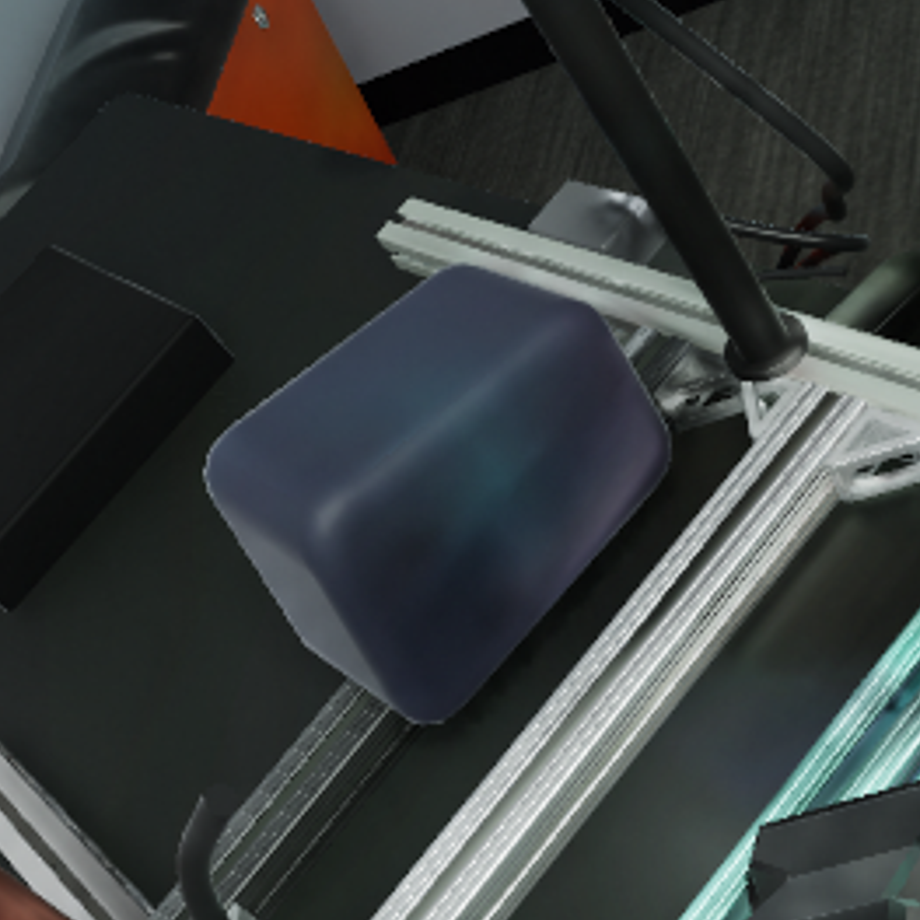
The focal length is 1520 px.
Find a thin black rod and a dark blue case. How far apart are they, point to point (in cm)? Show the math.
Thin black rod: at (683, 43), depth ≈ 73.7 cm
Dark blue case: at (470, 505), depth ≈ 72.4 cm
Offset in the image plane ≈ 24.7 cm
Depth offset = 73.7 - 72.4 = 1.3 cm
Total distance = √(offset in the image plane² + depth offset²) = √(24.7² + 1.3²) = 24.7 cm
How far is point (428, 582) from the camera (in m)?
0.726
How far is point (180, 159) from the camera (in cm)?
134.2
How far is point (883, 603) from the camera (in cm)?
72.4
